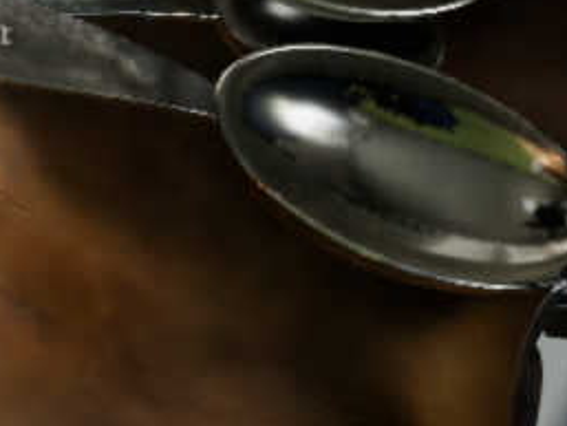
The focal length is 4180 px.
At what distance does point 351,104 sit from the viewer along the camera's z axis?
0.50 m

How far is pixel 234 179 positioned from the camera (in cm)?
50.0

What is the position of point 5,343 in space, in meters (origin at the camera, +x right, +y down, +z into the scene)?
(-0.031, 0.014, 0.464)

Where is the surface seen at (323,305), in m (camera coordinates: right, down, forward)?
(0.005, 0.011, 0.493)

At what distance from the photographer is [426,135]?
19.78 inches

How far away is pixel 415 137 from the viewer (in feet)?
1.65

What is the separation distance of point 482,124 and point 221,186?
3.2 cm

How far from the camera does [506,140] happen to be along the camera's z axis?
1.651 ft

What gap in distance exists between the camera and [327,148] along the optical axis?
49.7 cm

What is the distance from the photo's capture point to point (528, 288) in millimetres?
488

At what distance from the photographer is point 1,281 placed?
0.47 metres

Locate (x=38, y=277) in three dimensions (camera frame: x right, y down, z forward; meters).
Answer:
(-0.028, 0.007, 0.475)

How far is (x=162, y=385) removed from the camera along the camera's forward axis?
0.47m
